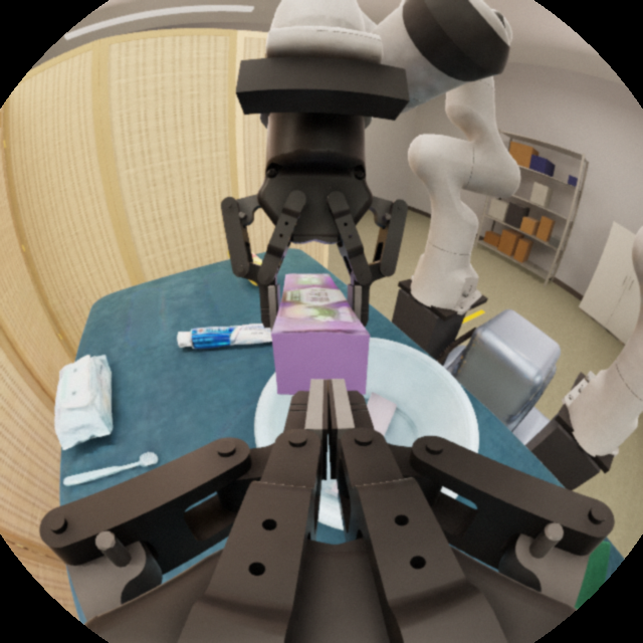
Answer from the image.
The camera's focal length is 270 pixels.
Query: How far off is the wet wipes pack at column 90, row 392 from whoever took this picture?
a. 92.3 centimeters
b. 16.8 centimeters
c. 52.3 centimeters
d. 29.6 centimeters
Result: d.
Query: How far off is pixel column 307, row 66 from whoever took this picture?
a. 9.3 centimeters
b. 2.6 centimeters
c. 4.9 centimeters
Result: a.
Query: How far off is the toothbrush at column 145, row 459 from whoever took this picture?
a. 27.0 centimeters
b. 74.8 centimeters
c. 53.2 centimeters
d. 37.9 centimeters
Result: a.
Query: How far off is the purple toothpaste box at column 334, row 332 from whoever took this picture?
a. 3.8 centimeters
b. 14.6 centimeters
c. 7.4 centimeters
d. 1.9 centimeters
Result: b.
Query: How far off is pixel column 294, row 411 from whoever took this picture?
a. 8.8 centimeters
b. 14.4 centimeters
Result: a.
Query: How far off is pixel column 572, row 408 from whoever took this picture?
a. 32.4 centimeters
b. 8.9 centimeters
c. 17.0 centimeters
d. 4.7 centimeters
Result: a.
